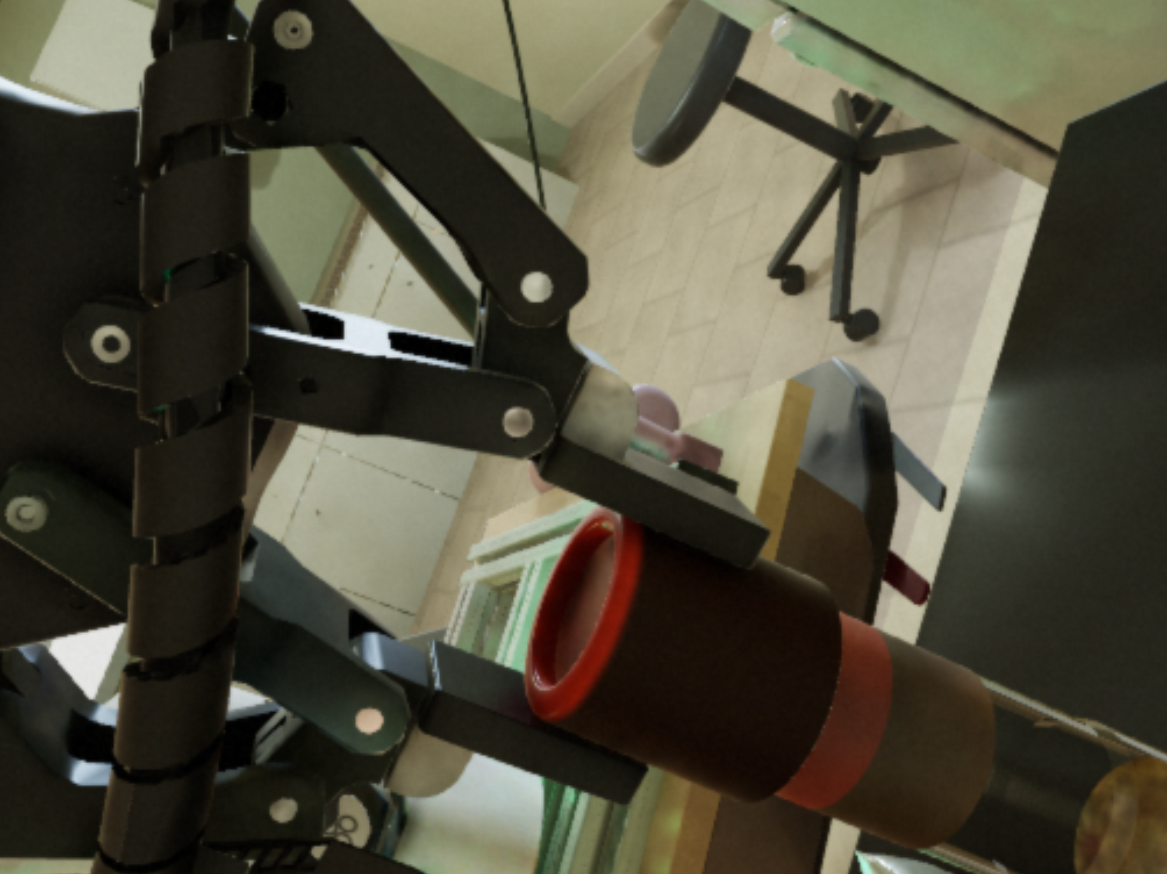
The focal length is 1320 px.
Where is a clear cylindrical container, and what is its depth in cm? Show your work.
Location: (1154, 861)
Opposite edges: (978, 873), (1048, 706)
Size in the image = √((1048 - 978)² + (873 - 706)²) = 181 px
Actual size ≈ 3.0 cm
Distance = focal length × actual size / size in the image = 1320 × 3.0 / 181 = 21.9 cm
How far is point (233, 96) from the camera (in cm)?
13.5
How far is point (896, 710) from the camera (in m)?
0.21
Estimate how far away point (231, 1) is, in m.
0.14
